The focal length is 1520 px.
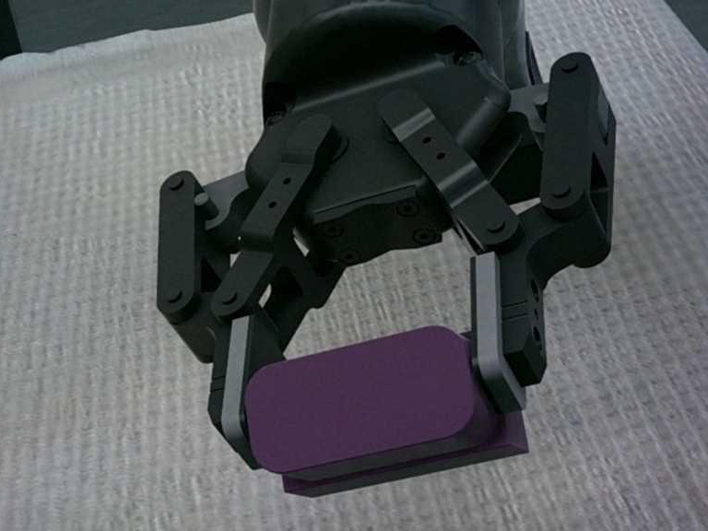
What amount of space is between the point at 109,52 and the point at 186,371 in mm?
376

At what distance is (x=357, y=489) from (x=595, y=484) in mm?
99

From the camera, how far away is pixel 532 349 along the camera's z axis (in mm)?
374

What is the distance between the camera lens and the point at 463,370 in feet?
1.205

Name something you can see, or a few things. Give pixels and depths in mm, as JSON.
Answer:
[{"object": "purple brick", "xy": [337, 426], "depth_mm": 376}]

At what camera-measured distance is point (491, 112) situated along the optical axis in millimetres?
429

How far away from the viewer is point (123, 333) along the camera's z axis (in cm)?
75.3

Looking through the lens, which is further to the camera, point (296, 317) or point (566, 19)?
point (566, 19)

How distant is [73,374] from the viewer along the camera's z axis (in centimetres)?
73.1

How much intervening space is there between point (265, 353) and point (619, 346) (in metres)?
0.313

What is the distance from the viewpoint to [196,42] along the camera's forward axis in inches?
40.19

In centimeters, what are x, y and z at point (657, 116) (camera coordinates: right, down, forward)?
(17.0, -8.3, 85.3)

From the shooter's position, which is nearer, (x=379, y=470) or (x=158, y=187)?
(x=379, y=470)

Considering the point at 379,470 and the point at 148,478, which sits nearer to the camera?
the point at 379,470

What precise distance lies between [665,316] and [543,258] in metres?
0.320

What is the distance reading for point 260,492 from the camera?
0.643 meters

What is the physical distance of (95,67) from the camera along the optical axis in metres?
1.010

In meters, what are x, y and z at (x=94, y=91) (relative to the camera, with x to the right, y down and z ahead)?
(-0.168, -0.113, 0.980)
